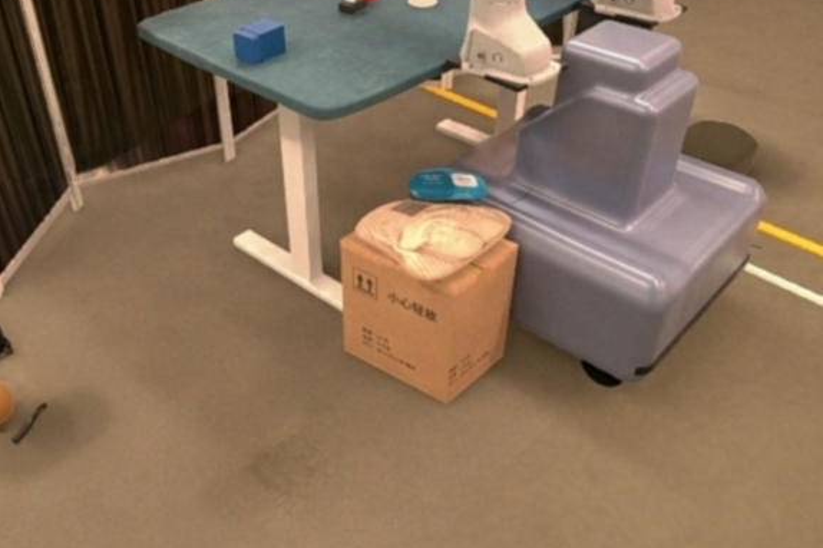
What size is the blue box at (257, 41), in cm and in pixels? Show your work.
Real size ≈ 11.5 cm
Opposite edges: (233, 45), (285, 37)
Apparent size = sqrt((285 - 233)^2 + (45 - 37)^2) = 53 px
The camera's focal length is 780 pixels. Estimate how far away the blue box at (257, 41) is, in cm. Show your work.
Distance from the camera = focal length * real size / apparent size = 780 * 11.5 / 53 = 169.2 cm
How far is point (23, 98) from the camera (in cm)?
226.1
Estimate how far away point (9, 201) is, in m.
2.262
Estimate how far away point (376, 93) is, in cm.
161.4
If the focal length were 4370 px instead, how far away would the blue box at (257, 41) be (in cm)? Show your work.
Distance from the camera = focal length * real size / apparent size = 4370 * 11.5 / 53 = 948.2 cm
